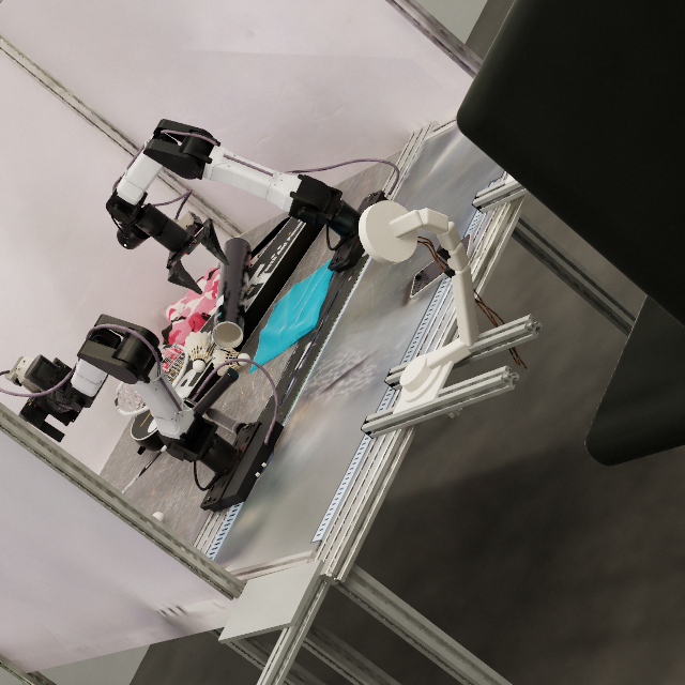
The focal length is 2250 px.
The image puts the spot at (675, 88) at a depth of 345 cm.
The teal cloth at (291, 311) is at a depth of 471 cm.
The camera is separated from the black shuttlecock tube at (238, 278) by 487 cm.
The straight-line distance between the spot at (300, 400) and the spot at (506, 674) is 79 cm.
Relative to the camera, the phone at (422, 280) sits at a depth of 424 cm.
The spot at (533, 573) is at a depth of 487 cm.
